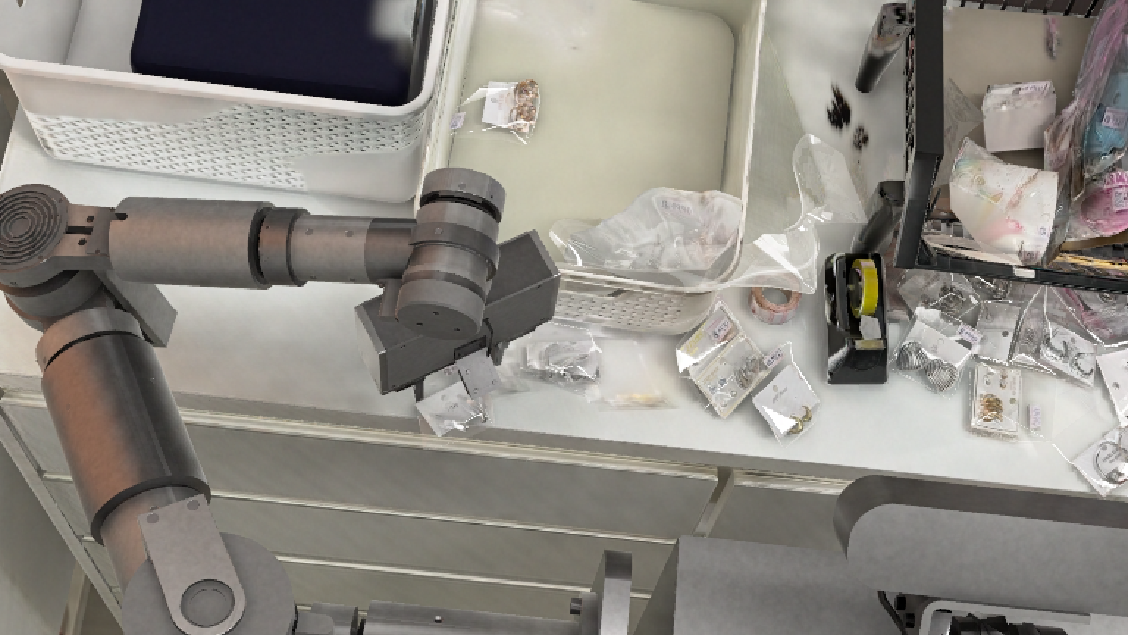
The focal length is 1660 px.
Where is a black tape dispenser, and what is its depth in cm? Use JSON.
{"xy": [851, 285], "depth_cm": 145.3}
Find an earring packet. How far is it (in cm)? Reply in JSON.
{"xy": [1003, 315], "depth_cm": 148.3}
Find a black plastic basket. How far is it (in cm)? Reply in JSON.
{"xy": [906, 203], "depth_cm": 129.7}
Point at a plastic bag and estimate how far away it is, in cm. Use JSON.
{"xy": [661, 227], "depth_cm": 139.0}
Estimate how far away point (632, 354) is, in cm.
146.3
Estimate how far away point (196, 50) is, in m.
1.392
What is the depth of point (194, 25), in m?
1.402
